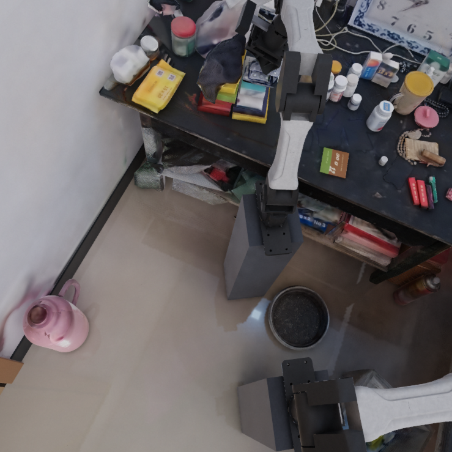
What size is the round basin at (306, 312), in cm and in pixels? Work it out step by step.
True size: about 23.0 cm
Opposite edges: (299, 285), (299, 350)
Size in the image = 350 - 285 = 65 px
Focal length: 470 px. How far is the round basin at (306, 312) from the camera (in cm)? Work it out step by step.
Depth = focal length * true size / size in the image = 470 * 23.0 / 65 = 166.3 cm
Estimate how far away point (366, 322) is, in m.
1.808
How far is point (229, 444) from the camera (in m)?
1.568
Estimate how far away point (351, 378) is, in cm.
62.4
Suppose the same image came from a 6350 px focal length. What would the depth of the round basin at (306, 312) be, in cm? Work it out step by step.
Depth = focal length * true size / size in the image = 6350 * 23.0 / 65 = 2246.9 cm
